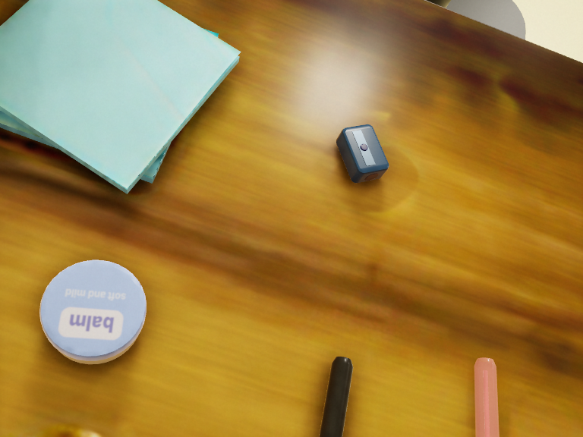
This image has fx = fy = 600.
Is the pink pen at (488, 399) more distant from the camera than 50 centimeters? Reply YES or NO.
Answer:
NO.
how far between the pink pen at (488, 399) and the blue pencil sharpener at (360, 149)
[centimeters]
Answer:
That's roughly 12.8 centimeters.
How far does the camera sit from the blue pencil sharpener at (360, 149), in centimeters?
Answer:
29.4 centimeters or so.
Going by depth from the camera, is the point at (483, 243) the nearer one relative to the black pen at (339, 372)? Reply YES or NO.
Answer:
NO.
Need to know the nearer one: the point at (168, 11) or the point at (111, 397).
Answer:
the point at (111, 397)
